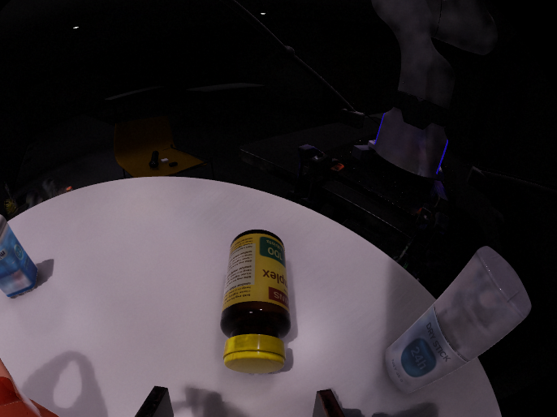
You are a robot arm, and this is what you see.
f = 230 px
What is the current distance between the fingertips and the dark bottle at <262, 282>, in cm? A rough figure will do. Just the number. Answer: 8
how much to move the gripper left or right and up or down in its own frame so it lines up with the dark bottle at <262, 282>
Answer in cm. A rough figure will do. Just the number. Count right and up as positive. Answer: (1, 5)
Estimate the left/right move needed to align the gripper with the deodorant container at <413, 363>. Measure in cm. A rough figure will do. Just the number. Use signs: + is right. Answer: 11
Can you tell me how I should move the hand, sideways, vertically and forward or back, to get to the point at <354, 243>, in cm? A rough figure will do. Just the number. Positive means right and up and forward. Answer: (13, 7, 15)
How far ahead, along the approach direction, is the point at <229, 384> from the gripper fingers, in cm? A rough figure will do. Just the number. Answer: 4
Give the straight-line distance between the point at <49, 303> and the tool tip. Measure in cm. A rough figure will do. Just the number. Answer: 23
